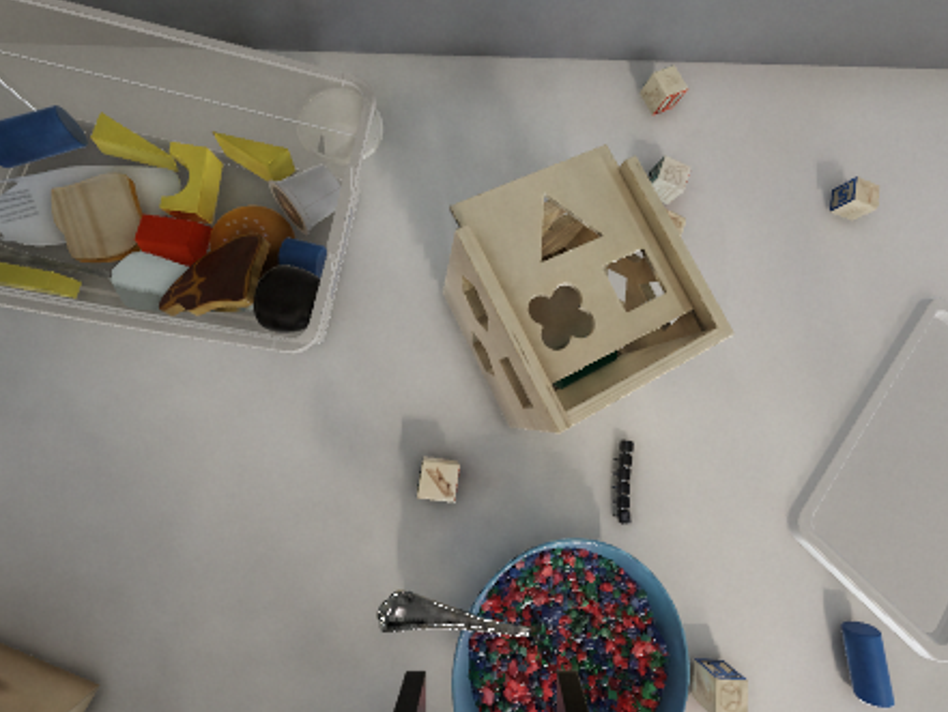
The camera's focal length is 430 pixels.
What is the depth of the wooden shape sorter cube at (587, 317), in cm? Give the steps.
Actual size ≈ 15.9 cm
Endpoints: (511, 181), (629, 393)
Apparent size = sqrt((629 - 511)^2 + (393 - 181)^2) = 243 px
Distance = focal length * actual size / apparent size = 430 * 15.9 / 243 = 28.1 cm
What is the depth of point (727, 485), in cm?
41.5
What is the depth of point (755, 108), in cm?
50.3
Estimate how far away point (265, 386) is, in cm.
36.3
